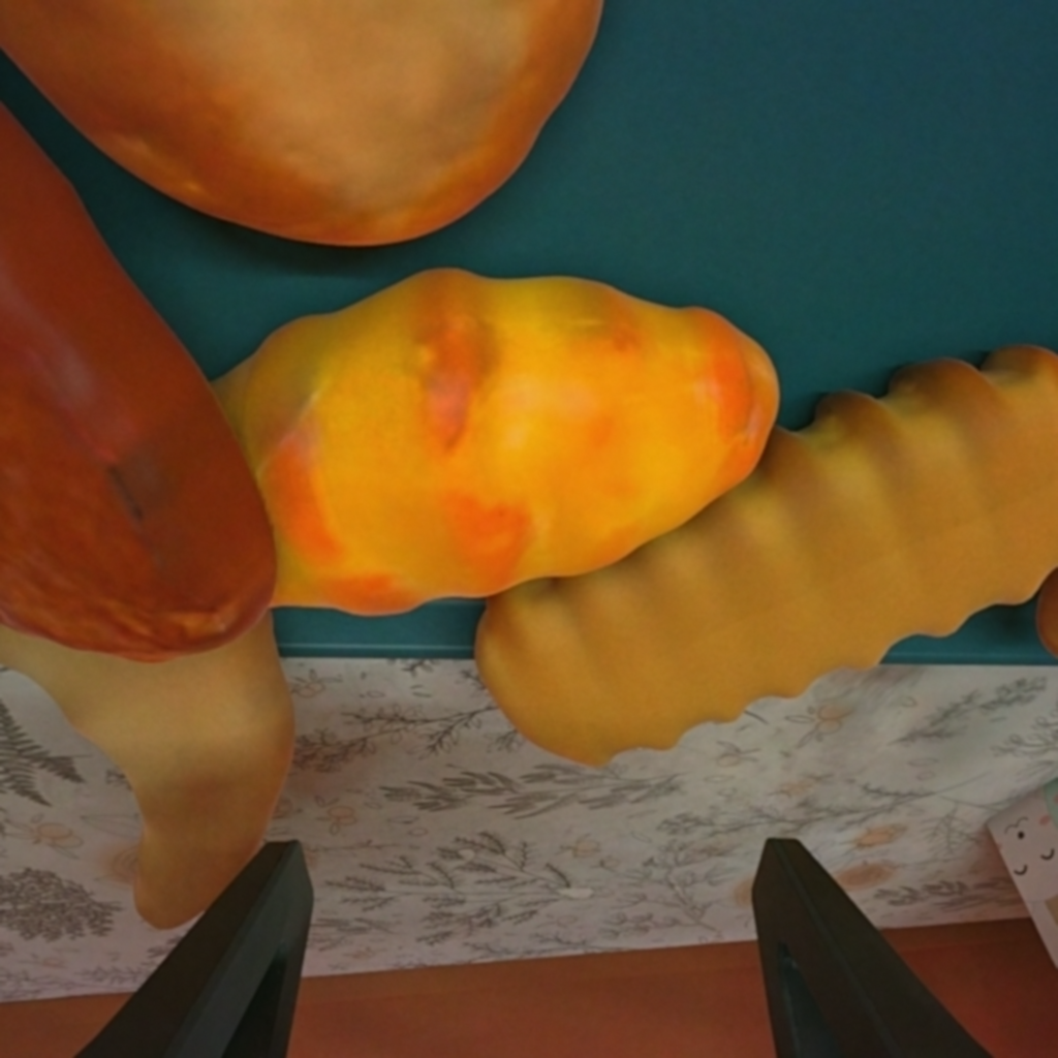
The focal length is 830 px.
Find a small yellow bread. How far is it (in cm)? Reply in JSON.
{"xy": [376, 480], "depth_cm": 14.0}
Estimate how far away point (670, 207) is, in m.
0.156
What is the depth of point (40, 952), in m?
0.350
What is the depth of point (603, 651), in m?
0.175
